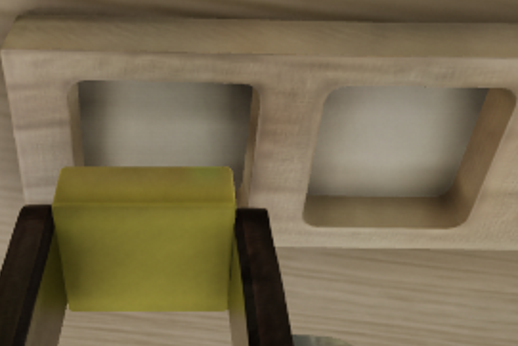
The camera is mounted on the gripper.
how wide the yellow block at (138,224) is?
a. 31 millimetres b. 20 millimetres c. 13 millimetres d. 48 millimetres
-> a
Depth estimate for the yellow block at (138,224), please.
a. 70 millimetres b. 106 millimetres
-> b
